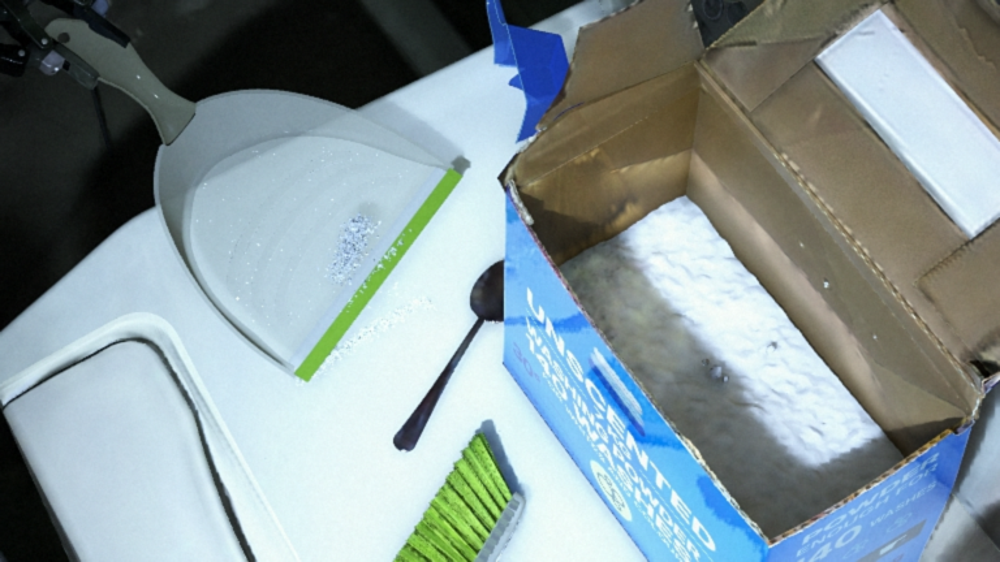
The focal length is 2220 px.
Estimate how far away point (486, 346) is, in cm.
163.6
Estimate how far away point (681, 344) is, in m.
1.517
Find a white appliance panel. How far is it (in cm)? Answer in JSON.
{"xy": [90, 474], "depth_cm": 164.9}
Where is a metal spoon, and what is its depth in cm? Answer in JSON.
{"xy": [486, 285], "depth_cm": 165.5}
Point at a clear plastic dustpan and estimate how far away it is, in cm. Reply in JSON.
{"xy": [305, 260], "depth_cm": 162.8}
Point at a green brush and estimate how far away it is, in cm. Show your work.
Pixel: (475, 509)
Opposite edges: (437, 497), (508, 541)
Apparent span = sqrt((508 - 437)**2 + (541 - 497)**2) = 84 px
Actual span ~ 5.8 cm
Distance = focal length * actual span / apparent span = 2220 * 5.8 / 84 = 153.3 cm
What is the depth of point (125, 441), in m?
1.642
